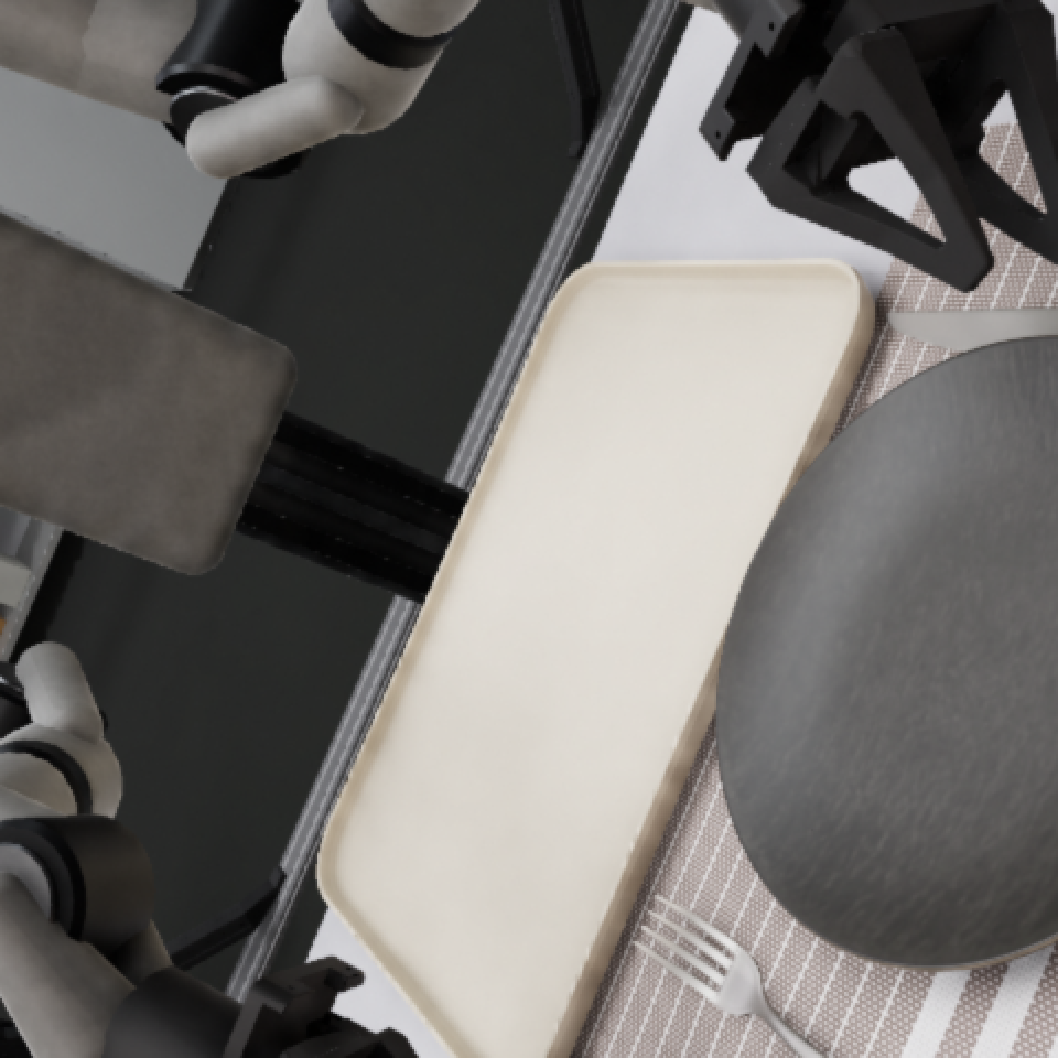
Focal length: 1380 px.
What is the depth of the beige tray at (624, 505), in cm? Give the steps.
Physical size: about 38.9 cm
Opposite edges: (416, 1015), (735, 260)
Size in the image = sqrt((735 - 416)^2 + (1015 - 260)^2) = 820 px
Depth = focal length * physical size / size in the image = 1380 * 38.9 / 820 = 65.5 cm
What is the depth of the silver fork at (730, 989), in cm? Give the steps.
Physical size: about 2.3 cm
Opposite edges: (718, 1007), (754, 958)
Size in the image = sqrt((754 - 718)^2 + (1007 - 958)^2) = 61 px
Depth = focal length * physical size / size in the image = 1380 * 2.3 / 61 = 52.0 cm
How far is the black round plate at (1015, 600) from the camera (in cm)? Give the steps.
Physical size: about 20.9 cm
Opposite edges: (947, 359), (947, 972)
Size in the image = 972 - 359 = 613 px
Depth = focal length * physical size / size in the image = 1380 * 20.9 / 613 = 47.1 cm
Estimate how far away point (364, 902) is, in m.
0.74
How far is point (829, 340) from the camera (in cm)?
58.0
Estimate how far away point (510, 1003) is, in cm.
59.9
